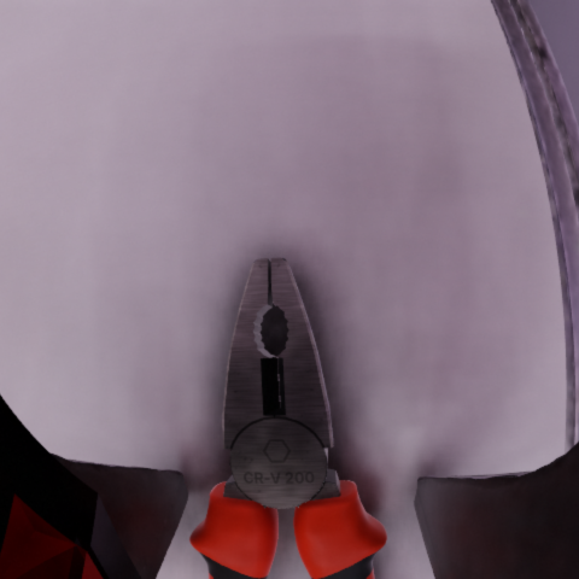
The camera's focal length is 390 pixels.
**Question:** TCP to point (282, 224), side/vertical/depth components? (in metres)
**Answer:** 0.006 metres left; 0.070 metres up; 0.037 metres forward.

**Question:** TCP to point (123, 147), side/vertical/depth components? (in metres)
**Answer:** 0.070 metres left; 0.101 metres up; 0.052 metres forward.

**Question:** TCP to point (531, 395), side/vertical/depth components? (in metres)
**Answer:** 0.077 metres right; 0.018 metres up; 0.013 metres forward.

